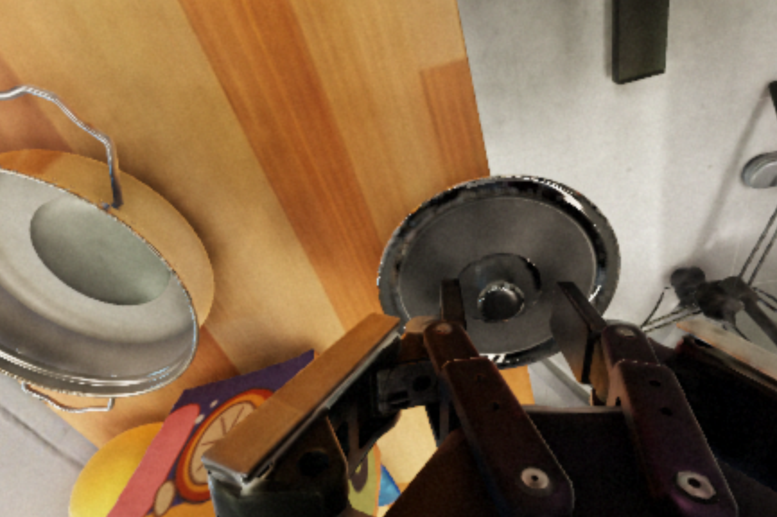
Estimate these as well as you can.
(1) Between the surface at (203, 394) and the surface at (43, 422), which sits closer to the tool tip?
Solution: the surface at (203, 394)
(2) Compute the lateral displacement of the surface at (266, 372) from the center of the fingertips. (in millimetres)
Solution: left 104 mm
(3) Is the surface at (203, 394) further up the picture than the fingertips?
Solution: no
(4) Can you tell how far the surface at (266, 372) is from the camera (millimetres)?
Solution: approximately 191 mm
